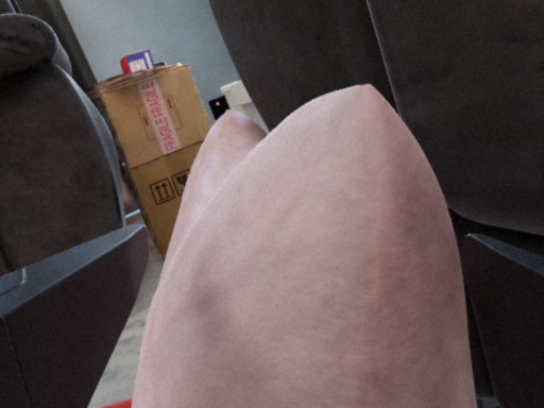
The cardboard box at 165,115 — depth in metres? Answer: 0.974 m
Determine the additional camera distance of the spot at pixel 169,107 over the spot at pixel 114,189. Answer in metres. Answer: 0.199 m
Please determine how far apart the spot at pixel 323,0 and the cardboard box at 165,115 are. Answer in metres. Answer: 0.802 m
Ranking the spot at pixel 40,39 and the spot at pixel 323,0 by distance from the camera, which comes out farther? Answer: the spot at pixel 40,39
